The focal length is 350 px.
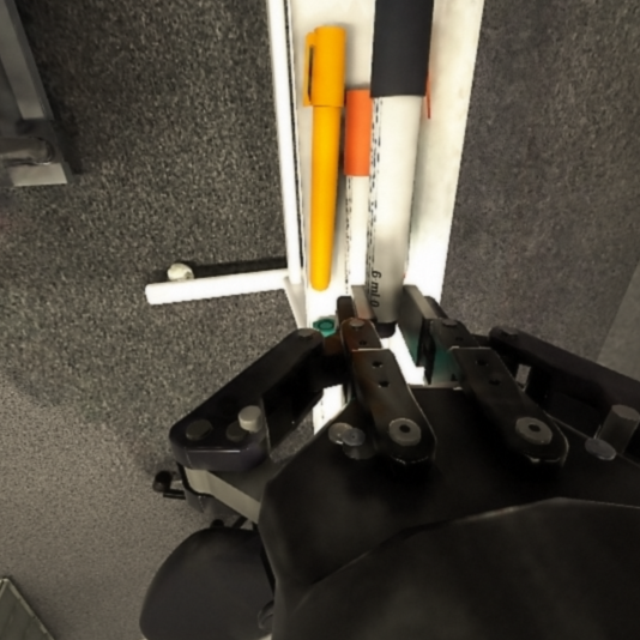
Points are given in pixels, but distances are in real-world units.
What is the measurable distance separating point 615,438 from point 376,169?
10.9 centimetres

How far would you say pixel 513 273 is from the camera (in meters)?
1.26

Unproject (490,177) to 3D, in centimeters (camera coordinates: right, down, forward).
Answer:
(51.9, -43.4, 106.7)

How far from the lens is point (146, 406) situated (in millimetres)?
1179

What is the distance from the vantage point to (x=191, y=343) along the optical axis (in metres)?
1.10

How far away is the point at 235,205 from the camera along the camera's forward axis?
94.0 cm

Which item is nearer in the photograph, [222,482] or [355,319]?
[222,482]

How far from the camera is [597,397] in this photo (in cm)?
9.5

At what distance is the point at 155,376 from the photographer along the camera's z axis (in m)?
1.13

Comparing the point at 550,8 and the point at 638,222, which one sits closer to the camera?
the point at 550,8

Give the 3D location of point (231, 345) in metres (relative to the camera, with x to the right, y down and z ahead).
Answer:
(-0.284, 0.080, 1.141)

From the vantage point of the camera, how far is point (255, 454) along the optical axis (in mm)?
80

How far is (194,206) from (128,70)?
1.005 feet

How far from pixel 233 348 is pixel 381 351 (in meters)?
1.09

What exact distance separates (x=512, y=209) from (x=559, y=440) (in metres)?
1.27

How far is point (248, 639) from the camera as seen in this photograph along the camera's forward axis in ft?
3.64

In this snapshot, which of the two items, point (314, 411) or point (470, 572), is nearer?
point (470, 572)
